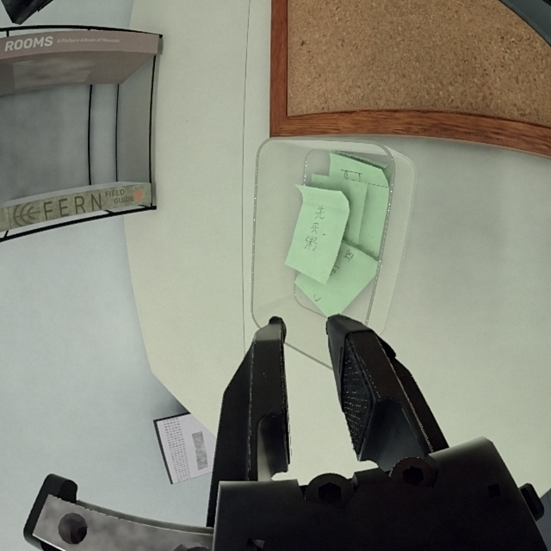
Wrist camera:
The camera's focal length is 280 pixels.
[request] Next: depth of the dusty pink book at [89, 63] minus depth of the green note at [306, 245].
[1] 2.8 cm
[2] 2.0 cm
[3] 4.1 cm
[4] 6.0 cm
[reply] 4
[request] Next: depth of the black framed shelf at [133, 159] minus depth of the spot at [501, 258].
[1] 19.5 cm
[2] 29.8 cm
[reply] 2
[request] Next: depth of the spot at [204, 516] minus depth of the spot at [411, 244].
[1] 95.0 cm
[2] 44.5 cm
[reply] 1
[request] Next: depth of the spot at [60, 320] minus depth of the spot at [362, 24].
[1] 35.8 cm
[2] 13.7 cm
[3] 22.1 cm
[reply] 1
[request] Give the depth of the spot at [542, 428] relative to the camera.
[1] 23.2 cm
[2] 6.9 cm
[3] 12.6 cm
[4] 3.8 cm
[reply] 3
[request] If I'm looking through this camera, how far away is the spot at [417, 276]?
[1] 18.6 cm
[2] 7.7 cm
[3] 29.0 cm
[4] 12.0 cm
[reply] 1
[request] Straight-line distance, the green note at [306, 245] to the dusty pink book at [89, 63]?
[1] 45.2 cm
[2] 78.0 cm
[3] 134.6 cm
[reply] 1
